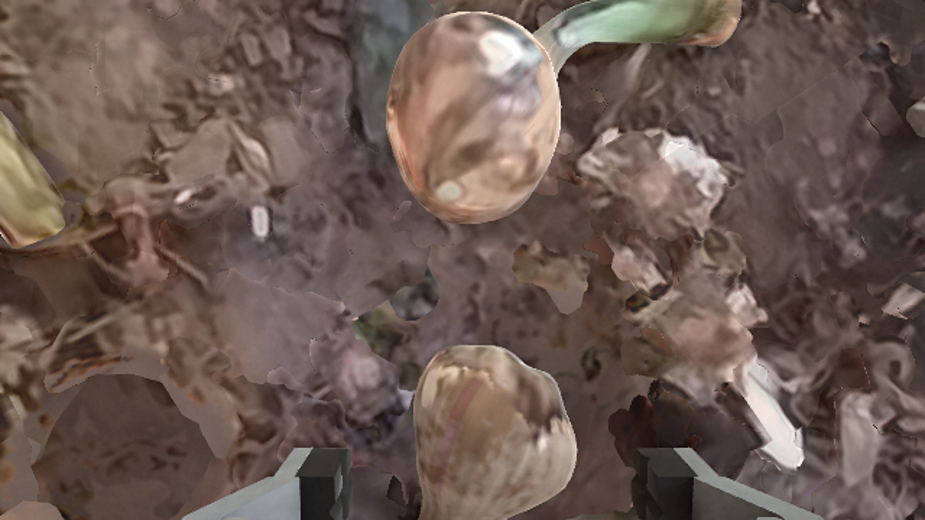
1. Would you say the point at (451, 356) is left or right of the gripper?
left
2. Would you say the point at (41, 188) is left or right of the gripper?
left
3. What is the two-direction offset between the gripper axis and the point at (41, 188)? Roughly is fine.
13 cm left / 8 cm up
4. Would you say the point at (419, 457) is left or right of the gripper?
left
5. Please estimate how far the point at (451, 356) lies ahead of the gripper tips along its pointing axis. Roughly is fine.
1 cm
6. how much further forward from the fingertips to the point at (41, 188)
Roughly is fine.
2 cm
